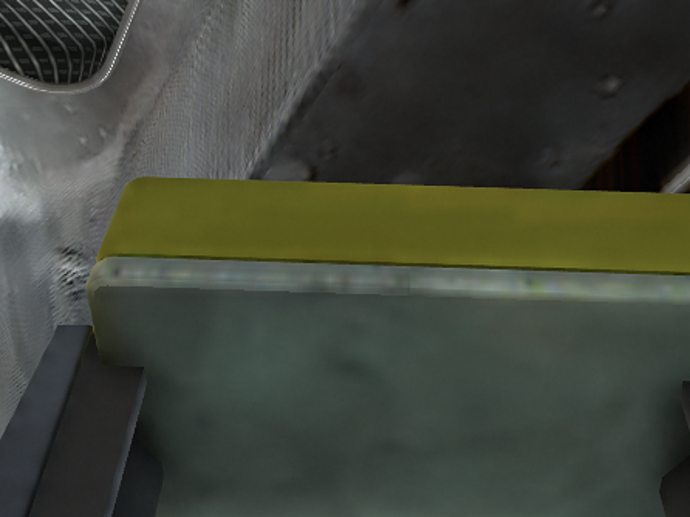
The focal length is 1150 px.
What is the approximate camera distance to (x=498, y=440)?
0.140 meters

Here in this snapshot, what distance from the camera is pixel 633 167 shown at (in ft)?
0.841

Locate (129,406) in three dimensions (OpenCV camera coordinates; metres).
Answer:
(-0.024, 0.017, 0.131)

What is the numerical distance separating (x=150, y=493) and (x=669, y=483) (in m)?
0.063

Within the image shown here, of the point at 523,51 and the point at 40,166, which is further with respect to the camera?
the point at 40,166

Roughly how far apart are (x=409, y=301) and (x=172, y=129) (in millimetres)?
331

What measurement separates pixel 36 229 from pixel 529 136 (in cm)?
33.2

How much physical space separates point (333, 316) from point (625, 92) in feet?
0.467

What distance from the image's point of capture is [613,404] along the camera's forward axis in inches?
5.30

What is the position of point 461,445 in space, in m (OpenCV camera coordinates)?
(0.014, 0.023, 0.141)

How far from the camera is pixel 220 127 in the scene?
13.89 inches

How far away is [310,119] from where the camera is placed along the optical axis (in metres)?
0.270

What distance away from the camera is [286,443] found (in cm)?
14.3

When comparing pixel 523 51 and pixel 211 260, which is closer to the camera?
pixel 211 260

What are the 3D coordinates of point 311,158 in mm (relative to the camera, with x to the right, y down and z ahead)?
(-8, -24, 281)

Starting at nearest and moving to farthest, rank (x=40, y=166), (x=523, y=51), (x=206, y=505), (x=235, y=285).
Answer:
(x=235, y=285)
(x=206, y=505)
(x=523, y=51)
(x=40, y=166)

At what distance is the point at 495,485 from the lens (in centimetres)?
14.5

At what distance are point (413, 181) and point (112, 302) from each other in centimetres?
16.0

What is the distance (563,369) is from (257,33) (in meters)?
0.233

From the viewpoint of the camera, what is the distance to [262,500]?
15.0cm

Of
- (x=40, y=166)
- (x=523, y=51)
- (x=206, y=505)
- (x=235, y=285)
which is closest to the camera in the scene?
(x=235, y=285)

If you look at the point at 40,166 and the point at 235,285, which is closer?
the point at 235,285

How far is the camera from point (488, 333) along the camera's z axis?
12.9cm
